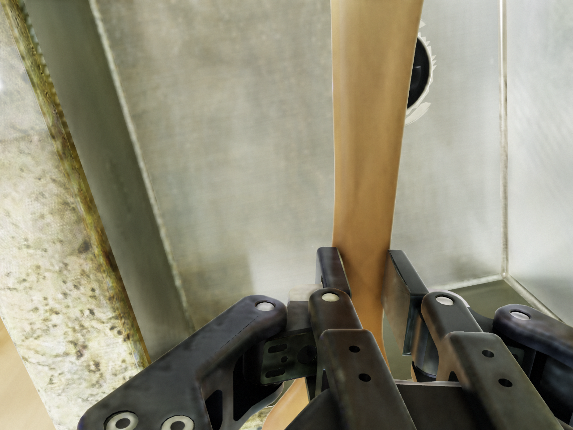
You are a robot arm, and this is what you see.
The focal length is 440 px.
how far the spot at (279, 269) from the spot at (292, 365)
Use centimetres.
It's about 40 cm.
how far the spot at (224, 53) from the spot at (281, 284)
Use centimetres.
It's about 26 cm.
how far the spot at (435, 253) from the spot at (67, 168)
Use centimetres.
It's about 40 cm.
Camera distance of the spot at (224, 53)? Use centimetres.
Looks like 43 cm.
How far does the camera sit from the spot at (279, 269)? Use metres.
Estimated at 0.51 m.
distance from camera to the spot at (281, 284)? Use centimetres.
52 cm or so.
